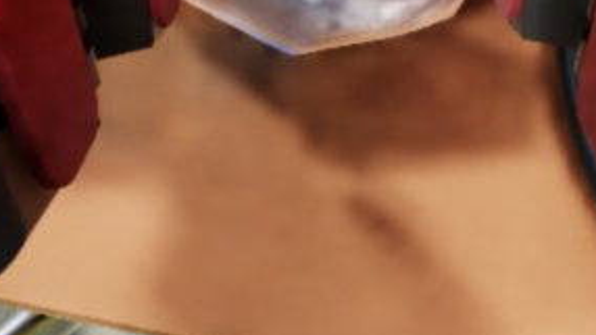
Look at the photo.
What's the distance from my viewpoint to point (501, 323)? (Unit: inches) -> 6.8
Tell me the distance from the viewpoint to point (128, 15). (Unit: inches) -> 5.1
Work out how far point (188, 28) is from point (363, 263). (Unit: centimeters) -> 10.7
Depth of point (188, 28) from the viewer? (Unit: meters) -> 0.193
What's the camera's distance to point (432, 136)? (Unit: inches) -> 7.3
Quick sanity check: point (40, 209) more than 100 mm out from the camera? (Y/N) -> N
